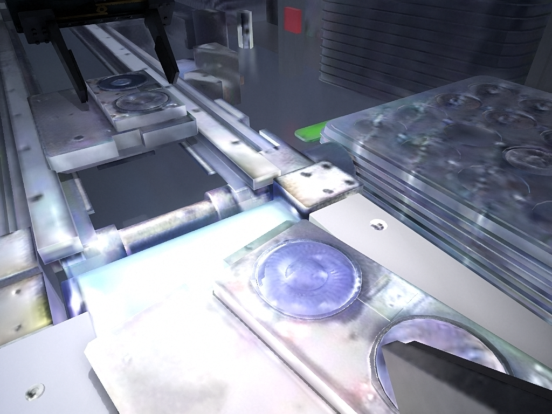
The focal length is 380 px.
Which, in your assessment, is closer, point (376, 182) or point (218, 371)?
point (218, 371)

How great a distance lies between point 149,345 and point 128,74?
0.341 m

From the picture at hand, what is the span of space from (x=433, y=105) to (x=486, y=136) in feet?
0.255

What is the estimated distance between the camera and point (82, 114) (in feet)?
1.159

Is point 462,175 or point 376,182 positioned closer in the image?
point 462,175

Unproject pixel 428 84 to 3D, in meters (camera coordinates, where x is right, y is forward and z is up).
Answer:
(0.229, 0.576, 0.184)

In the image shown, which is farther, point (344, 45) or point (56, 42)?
point (344, 45)

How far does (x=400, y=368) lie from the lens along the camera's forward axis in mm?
74

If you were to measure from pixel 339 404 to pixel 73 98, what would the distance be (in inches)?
15.10

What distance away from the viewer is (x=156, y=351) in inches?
6.17

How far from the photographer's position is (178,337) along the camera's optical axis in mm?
162

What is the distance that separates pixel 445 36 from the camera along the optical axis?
1.741 feet

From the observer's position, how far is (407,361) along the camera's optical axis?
70 millimetres

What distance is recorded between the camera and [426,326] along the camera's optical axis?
0.487ft

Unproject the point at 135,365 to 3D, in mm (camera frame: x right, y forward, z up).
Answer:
(-56, 152, -63)

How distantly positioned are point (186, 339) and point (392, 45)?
57.1 cm

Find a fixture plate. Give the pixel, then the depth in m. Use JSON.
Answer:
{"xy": [109, 125], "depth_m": 0.332}

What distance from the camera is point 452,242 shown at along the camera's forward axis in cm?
29.4
